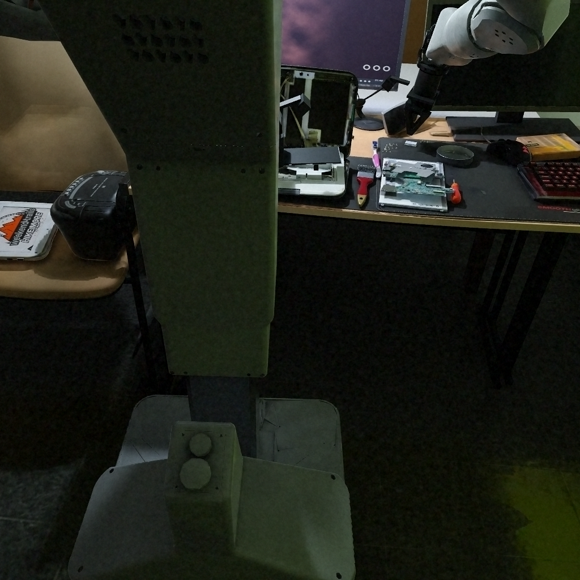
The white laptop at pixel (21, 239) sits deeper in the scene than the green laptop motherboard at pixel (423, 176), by 0.7 feet.
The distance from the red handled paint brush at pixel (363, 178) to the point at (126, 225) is 1.9 feet.
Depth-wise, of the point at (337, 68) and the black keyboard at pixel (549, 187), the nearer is the black keyboard at pixel (549, 187).
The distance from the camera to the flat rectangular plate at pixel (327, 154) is 3.8 feet.
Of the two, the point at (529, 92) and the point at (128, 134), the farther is the point at (529, 92).
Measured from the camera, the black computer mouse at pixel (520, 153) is 4.2 feet away.
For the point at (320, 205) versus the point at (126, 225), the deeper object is the point at (126, 225).
